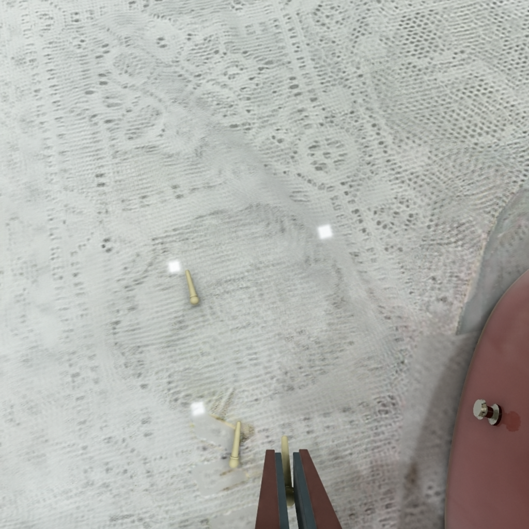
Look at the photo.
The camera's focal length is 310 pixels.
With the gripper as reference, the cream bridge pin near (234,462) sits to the left.
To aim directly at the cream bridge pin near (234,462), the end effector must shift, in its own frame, down.
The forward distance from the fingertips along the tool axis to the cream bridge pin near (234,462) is 8 centimeters.
